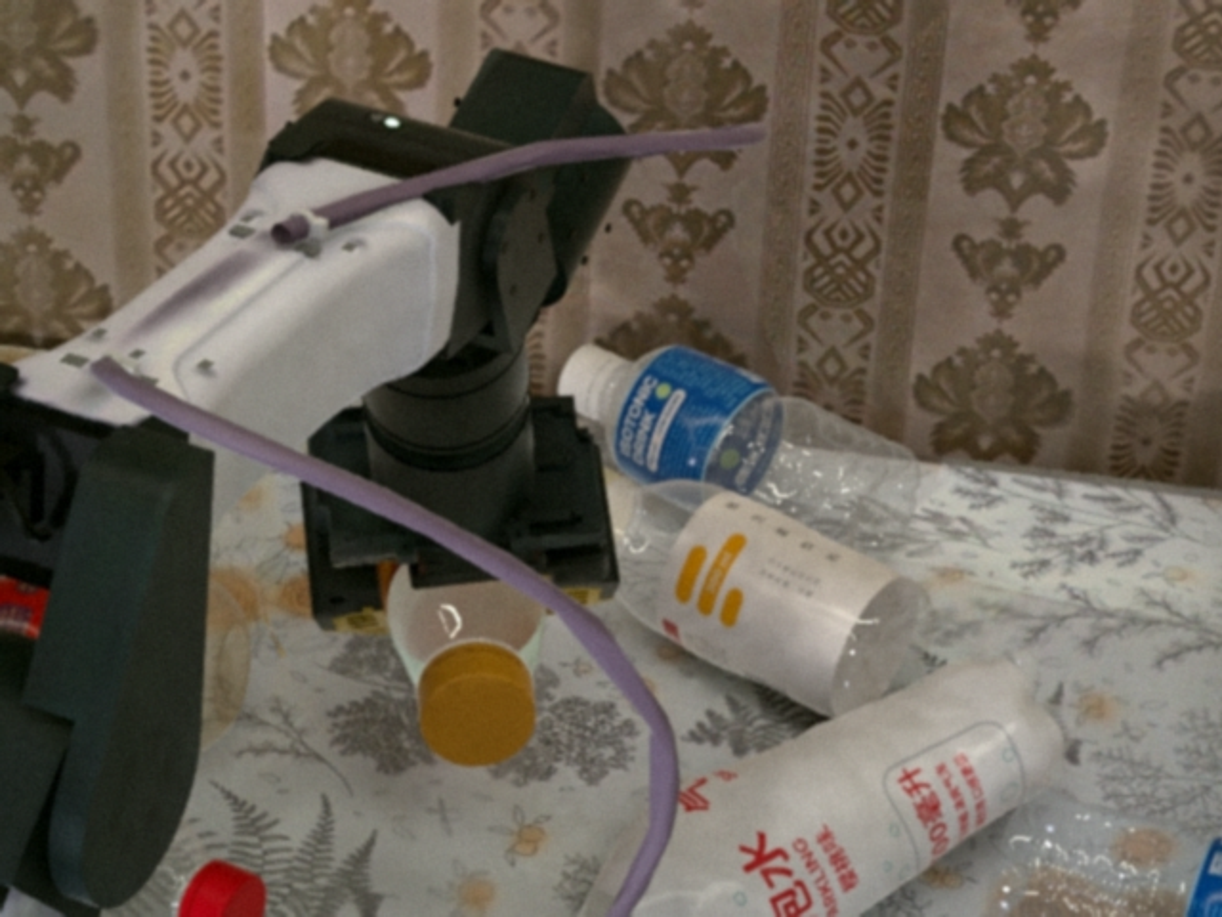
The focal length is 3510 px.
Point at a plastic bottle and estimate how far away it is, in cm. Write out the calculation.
Pixel: (804, 616)
Edges: (719, 666), (792, 519)
Span in pixels = sqrt((792 - 719)**2 + (666 - 519)**2) = 164 px
Physical span ~ 6.5 cm
Depth = focal length * physical span / span in pixels = 3510 * 6.5 / 164 = 139.1 cm
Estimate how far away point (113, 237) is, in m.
1.540
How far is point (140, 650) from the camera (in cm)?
90.3
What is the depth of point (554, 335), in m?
1.547
